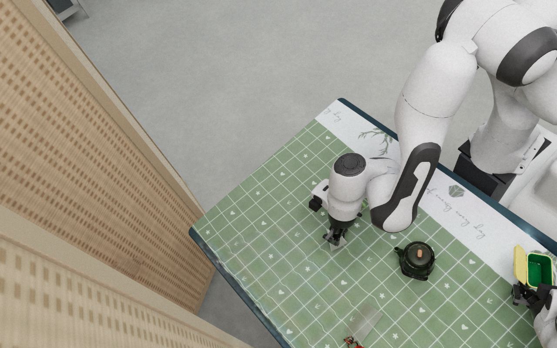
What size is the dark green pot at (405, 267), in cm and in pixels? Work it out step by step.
Actual size ≈ 10.9 cm
Edge pixels: (410, 242), (424, 280)
Size in pixels = √((424 - 410)² + (280 - 242)²) = 40 px
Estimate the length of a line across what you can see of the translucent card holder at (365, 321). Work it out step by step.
Actual size ≈ 5.5 cm
Edge pixels: (350, 321), (369, 331)
Size in pixels = √((369 - 350)² + (331 - 321)²) = 21 px
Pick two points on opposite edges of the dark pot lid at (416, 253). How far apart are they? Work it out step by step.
Actual size ≈ 5.8 cm
Edge pixels: (408, 249), (429, 259)
Size in pixels = √((429 - 408)² + (259 - 249)²) = 23 px
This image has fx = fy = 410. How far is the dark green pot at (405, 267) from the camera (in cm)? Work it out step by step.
Depth = focal length · actual size / size in pixels = 410 · 10.9 / 40 = 111.7 cm
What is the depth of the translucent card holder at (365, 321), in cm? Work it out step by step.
Depth = focal length · actual size / size in pixels = 410 · 5.5 / 21 = 107.4 cm
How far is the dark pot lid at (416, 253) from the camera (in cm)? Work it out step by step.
Depth = focal length · actual size / size in pixels = 410 · 5.8 / 23 = 103.4 cm
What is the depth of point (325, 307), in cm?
112.3
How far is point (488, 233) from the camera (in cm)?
114.5
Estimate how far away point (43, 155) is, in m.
0.927
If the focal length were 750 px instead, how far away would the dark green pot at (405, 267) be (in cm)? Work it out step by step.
Depth = focal length · actual size / size in pixels = 750 · 10.9 / 40 = 204.4 cm
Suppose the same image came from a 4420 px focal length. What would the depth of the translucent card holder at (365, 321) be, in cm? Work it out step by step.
Depth = focal length · actual size / size in pixels = 4420 · 5.5 / 21 = 1157.6 cm
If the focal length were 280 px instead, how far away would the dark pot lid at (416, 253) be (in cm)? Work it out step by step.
Depth = focal length · actual size / size in pixels = 280 · 5.8 / 23 = 70.6 cm
